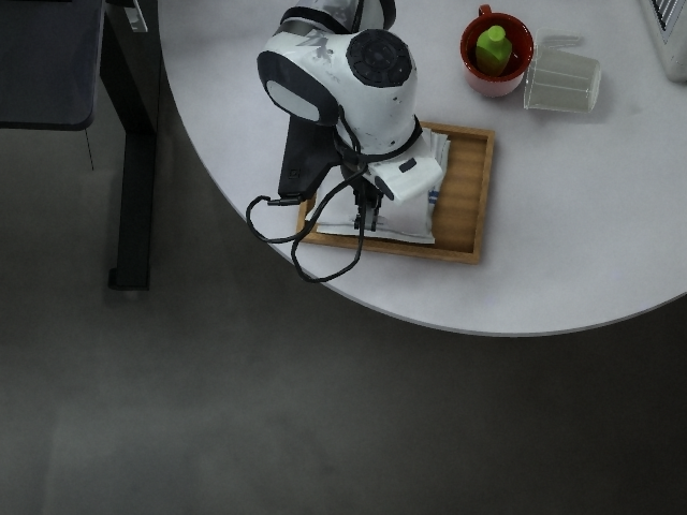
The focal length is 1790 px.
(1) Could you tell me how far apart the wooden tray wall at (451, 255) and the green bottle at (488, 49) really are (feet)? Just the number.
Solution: 0.8
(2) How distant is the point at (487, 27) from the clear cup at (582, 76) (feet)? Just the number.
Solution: 0.4
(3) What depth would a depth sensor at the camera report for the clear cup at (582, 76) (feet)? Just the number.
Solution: 7.3
